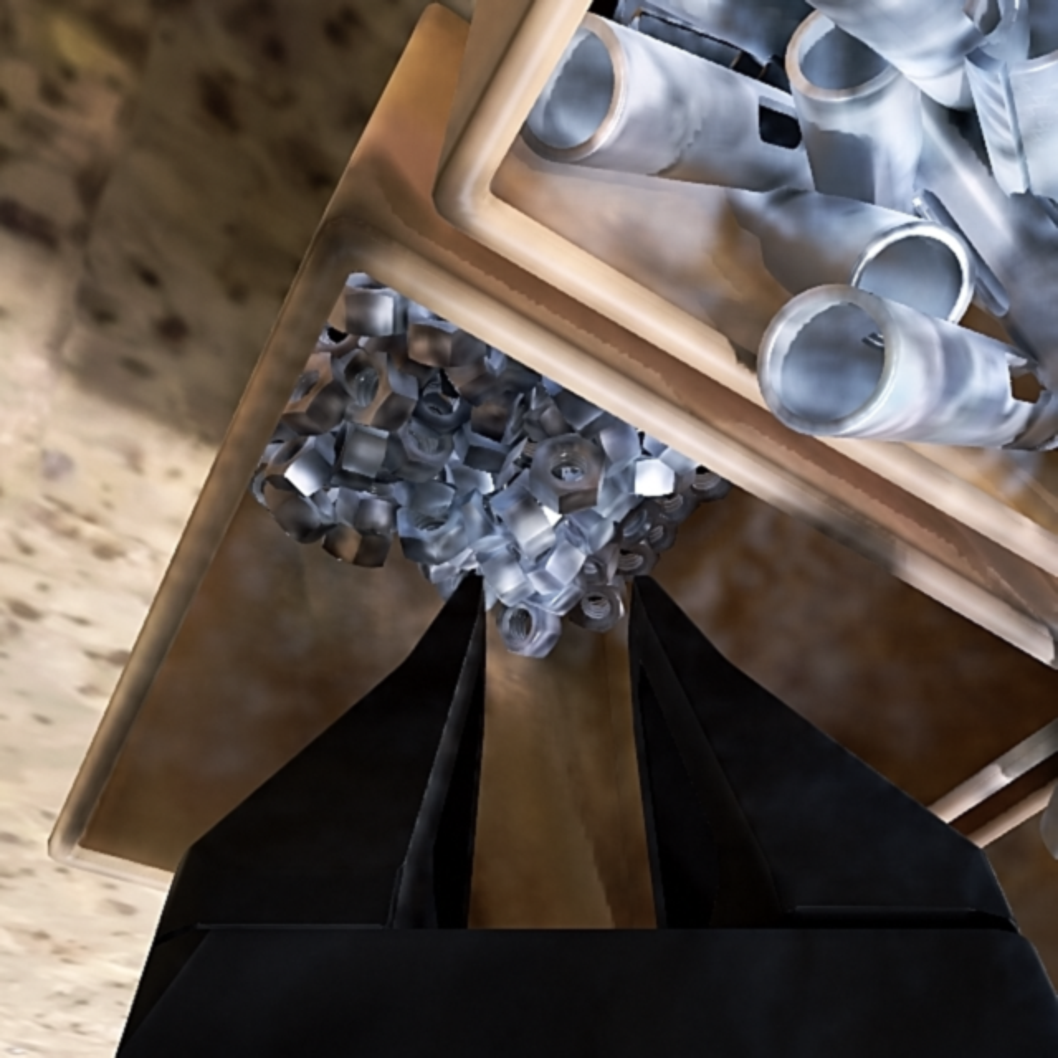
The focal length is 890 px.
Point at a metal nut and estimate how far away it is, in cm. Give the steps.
Location: (397, 392)
Endpoints: (370, 427), (388, 354)
Apparent size = sqrt((388 - 370)**2 + (427 - 354)**2) = 75 px
Real size ~ 1.4 cm
Distance from the camera = focal length * real size / apparent size = 890 * 1.4 / 75 = 16.6 cm
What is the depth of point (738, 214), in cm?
12.6
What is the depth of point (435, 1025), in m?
0.07
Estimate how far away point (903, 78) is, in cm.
8.8
